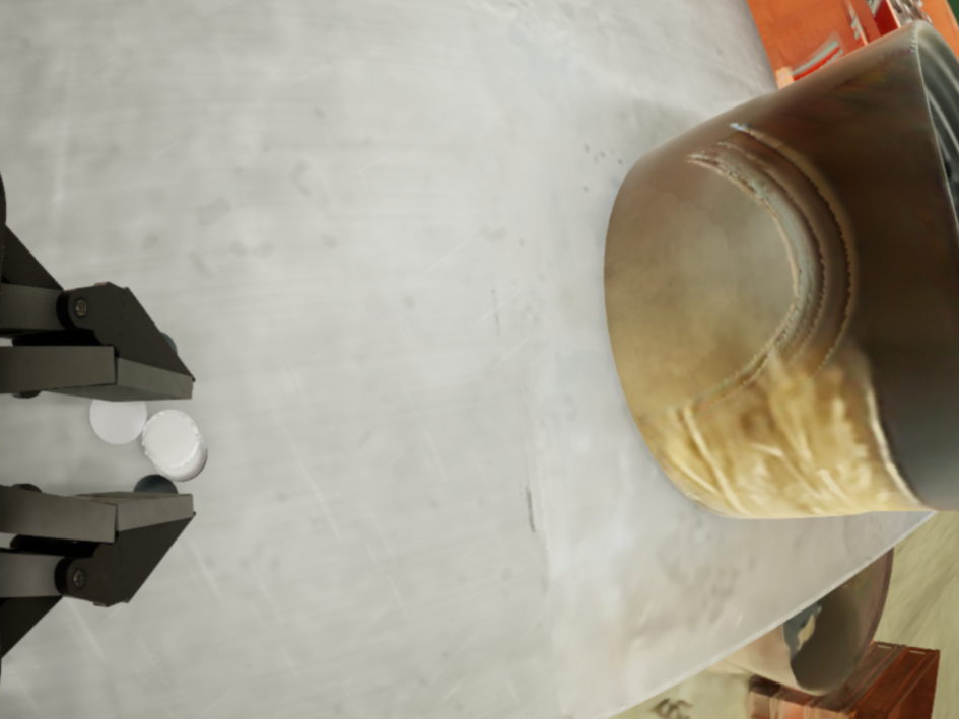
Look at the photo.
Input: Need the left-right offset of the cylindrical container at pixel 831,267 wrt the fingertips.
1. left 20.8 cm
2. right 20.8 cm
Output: 2
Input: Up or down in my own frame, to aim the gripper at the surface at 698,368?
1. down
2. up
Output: 2
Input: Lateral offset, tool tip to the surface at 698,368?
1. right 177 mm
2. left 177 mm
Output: 1
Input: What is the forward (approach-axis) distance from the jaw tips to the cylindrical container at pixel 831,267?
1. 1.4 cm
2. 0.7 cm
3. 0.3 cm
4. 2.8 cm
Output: 4
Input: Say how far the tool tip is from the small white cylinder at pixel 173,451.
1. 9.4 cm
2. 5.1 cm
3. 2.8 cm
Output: 3
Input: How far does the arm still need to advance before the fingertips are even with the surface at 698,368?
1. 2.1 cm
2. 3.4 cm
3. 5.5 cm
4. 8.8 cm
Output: 4
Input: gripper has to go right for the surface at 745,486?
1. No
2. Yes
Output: 2
